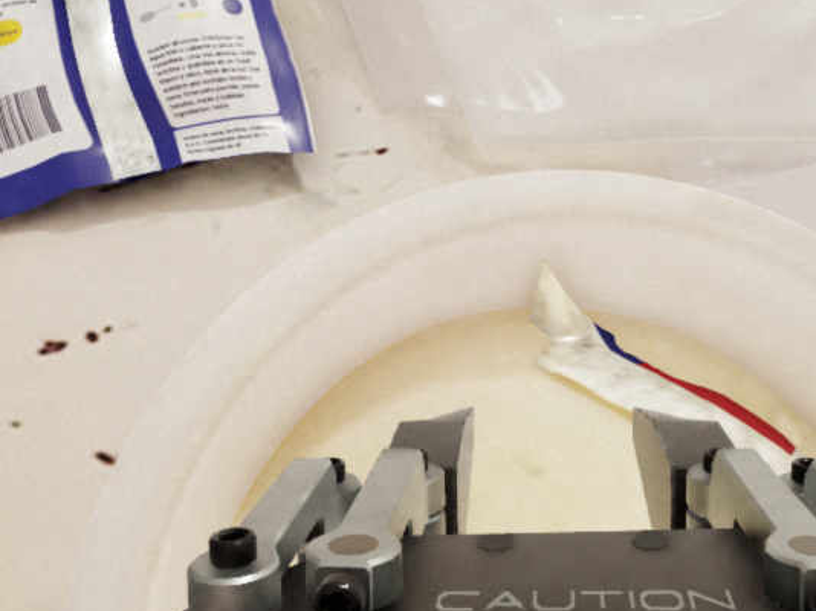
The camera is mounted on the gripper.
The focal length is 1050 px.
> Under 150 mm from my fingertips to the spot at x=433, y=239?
yes
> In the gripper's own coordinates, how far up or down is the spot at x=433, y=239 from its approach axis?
34 mm up
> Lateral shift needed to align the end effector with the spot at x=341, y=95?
86 mm to the left
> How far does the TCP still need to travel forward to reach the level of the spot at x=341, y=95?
237 mm
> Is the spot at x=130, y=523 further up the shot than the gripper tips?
no
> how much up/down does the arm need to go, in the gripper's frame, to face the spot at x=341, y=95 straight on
76 mm up
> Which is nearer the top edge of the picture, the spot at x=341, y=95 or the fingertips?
the spot at x=341, y=95
